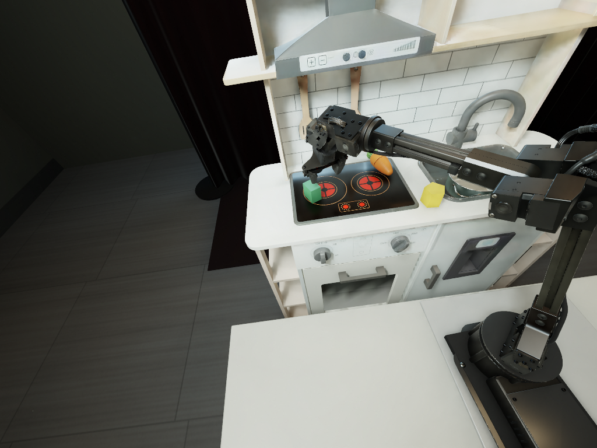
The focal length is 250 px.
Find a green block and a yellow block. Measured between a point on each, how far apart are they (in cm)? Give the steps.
Green block: pixel (314, 189), depth ~ 55.6 cm
Yellow block: pixel (434, 199), depth ~ 51.5 cm
Gap in the image plane ~ 24.9 cm
Depth gap = 55.6 - 51.5 = 4.1 cm
Distance = sqrt(gap in the image plane**2 + depth gap**2) = sqrt(24.9**2 + 4.1**2) = 25.2 cm
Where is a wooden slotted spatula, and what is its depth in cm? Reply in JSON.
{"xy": [305, 108], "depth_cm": 56.1}
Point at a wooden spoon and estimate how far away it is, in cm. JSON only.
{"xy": [354, 84], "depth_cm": 53.3}
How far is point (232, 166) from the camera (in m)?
1.529
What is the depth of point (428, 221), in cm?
51.0
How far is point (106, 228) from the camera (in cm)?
145.7
